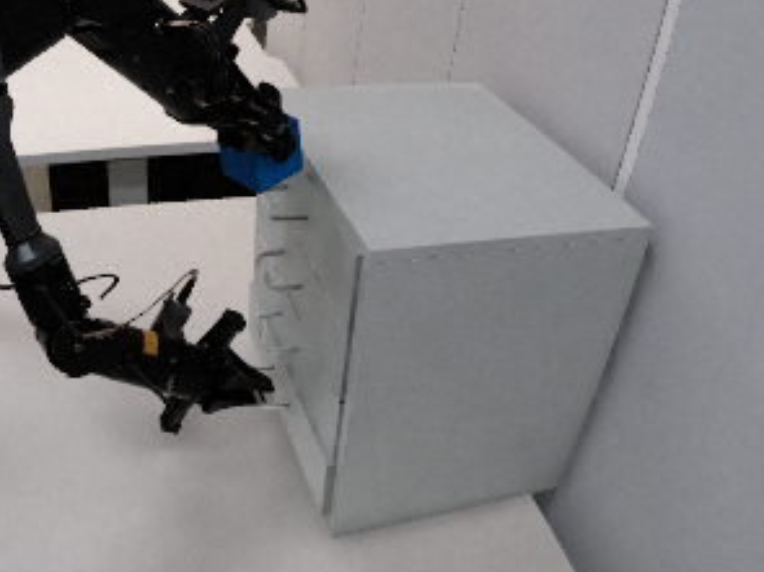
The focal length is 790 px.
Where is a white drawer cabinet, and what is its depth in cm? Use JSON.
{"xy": [449, 389], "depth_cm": 68.5}
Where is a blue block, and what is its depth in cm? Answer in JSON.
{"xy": [242, 164], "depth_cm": 61.3}
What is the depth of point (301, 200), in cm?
70.9
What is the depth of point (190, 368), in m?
0.77
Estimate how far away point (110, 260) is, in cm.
113.7
